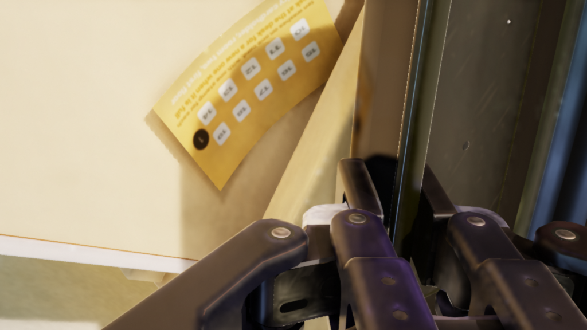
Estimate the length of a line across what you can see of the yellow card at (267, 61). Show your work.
Actual size ≈ 8.6 cm
Opposite edges: (185, 148), (324, 3)
Size in the image = √((324 − 185)² + (148 − 3)²) = 201 px
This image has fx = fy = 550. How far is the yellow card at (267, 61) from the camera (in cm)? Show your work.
Depth = focal length × actual size / size in the image = 550 × 8.6 / 201 = 23.5 cm
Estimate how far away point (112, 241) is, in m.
0.225
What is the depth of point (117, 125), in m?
0.207
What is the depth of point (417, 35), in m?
0.120
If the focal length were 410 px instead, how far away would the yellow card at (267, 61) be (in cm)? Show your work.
Depth = focal length × actual size / size in the image = 410 × 8.6 / 201 = 17.5 cm
